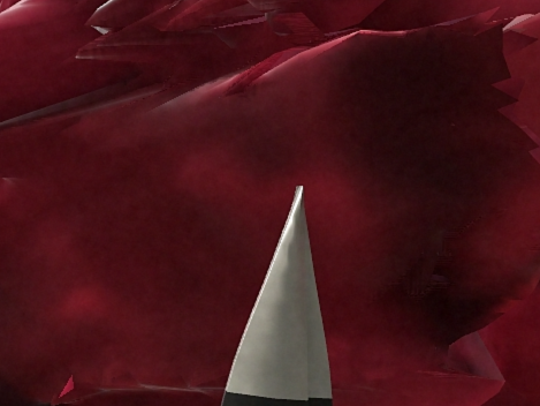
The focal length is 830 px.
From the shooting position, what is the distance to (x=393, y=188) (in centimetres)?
10.3

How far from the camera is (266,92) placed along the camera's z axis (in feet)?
0.335

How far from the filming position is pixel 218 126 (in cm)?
10.9

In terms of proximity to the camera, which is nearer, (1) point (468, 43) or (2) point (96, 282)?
(1) point (468, 43)

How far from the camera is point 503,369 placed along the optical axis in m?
0.148

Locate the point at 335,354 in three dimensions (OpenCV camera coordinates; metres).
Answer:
(0.010, 0.022, 0.122)

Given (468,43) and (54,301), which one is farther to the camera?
(54,301)

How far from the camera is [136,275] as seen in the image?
0.426ft

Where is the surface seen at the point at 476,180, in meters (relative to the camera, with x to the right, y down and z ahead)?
(0.026, -0.003, 0.104)

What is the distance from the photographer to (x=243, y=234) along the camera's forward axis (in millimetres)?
120

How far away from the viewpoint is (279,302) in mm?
78

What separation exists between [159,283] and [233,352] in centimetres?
1.6

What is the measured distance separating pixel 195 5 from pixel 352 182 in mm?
33

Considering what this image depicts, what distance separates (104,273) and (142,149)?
0.077 feet

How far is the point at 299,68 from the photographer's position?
99mm

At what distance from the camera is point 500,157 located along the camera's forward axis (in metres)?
0.106

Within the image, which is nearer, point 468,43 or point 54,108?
point 468,43

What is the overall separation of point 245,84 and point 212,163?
12 millimetres

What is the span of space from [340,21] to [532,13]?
26 mm

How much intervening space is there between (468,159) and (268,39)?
0.115 ft

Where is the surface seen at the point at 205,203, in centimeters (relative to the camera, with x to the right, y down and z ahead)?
(-0.9, 0.0, 11.9)
